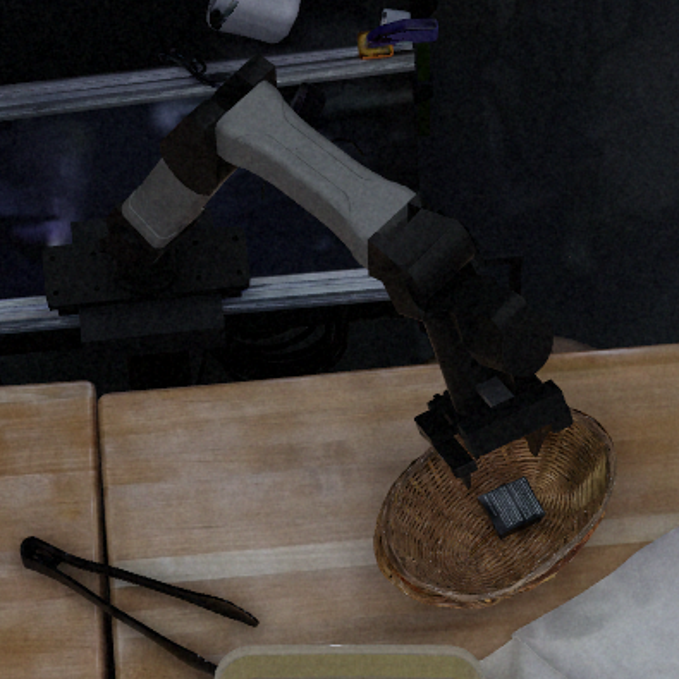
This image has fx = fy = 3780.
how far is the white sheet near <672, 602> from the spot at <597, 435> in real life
0.16 m
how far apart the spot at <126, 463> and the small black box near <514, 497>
0.37 m
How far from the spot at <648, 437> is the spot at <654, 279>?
1.24 m
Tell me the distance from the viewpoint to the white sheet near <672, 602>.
3.39 m
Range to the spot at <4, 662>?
3.38 m
